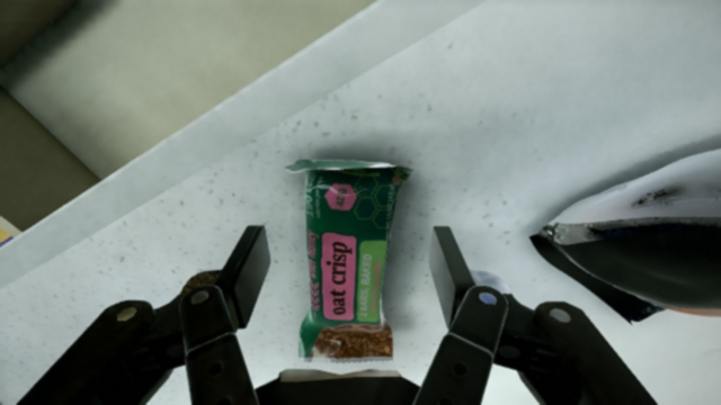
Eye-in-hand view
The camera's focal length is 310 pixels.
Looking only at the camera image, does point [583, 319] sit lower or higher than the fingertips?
lower
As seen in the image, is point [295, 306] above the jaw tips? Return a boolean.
false
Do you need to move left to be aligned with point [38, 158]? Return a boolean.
true
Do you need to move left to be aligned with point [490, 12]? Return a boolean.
false
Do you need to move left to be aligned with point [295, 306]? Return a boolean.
true
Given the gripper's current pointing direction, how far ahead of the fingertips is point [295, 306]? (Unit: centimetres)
2 centimetres
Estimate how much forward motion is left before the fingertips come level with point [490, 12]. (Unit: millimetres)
17 millimetres
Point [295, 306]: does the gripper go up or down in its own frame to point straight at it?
down
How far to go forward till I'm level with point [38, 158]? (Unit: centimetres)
16 centimetres
